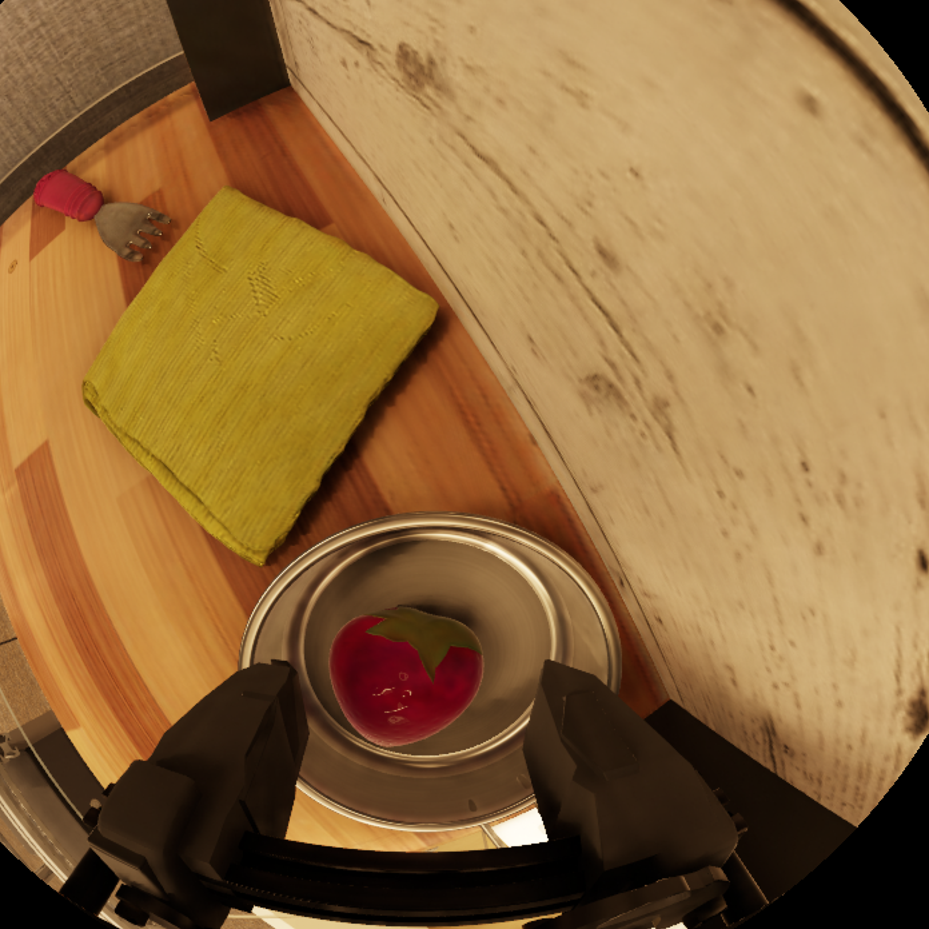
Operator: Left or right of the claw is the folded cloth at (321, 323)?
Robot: Left
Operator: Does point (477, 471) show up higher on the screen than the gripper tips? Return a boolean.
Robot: True
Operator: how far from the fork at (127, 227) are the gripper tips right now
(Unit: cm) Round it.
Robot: 20 cm
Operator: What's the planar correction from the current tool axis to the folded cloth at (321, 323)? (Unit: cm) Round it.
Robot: 3 cm to the left, 9 cm up
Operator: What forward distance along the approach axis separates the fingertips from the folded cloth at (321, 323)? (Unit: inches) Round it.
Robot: 2 in
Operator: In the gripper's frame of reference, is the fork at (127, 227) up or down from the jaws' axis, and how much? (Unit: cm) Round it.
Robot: 14 cm up
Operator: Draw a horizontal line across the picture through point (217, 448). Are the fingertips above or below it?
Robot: Below
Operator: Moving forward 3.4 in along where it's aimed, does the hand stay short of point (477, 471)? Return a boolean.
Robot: False
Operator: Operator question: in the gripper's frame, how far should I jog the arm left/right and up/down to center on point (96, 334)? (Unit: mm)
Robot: 131 mm to the left, 93 mm up
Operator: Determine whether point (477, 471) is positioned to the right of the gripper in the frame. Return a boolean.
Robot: True
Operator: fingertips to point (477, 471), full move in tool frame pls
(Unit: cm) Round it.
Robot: 2 cm to the right, 4 cm up, 5 cm forward
